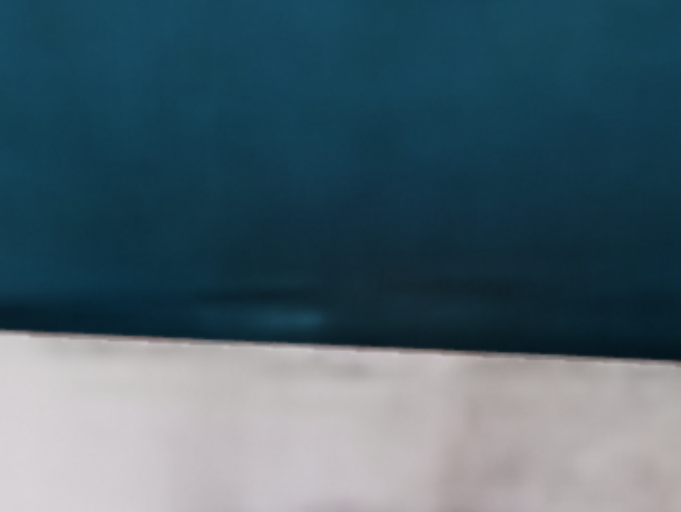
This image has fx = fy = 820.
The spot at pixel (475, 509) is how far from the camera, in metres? 0.128 metres
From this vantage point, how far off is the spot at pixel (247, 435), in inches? 4.9 inches
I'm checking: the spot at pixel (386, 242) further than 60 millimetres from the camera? Yes
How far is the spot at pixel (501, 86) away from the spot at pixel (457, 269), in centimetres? 2.8 centimetres
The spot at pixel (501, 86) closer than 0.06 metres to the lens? No
